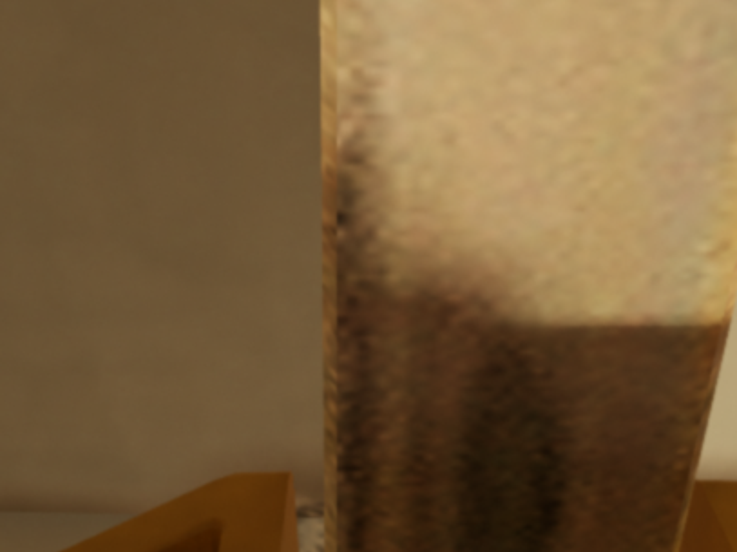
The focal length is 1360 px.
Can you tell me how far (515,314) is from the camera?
0.219 feet

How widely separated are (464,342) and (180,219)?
0.094 m

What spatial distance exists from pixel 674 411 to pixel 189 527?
0.101 feet

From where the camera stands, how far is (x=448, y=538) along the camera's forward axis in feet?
0.267

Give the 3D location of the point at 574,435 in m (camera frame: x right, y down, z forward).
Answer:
(0.011, 0.009, 0.074)

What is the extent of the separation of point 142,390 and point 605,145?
0.443ft

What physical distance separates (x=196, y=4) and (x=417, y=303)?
0.074m

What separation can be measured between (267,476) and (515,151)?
3.9 centimetres

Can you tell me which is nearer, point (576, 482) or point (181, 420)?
point (576, 482)

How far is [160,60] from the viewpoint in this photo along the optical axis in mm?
138

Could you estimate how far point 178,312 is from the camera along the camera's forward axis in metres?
0.172

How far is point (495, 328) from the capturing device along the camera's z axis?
2.66 inches

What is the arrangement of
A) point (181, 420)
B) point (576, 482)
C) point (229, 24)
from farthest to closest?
point (181, 420) → point (229, 24) → point (576, 482)

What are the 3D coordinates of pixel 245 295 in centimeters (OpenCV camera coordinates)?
(-1.5, 0.2, 17.0)

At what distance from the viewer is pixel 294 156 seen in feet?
0.491

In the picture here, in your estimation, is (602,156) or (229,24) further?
(229,24)

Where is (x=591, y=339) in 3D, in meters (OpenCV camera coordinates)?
(0.011, 0.003, 0.068)

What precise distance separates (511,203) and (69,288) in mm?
115

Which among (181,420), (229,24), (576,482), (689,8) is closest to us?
(689,8)

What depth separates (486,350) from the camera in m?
0.069

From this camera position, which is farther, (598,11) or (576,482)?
(576,482)

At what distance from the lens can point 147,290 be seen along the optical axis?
0.168 meters

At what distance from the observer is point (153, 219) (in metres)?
0.158
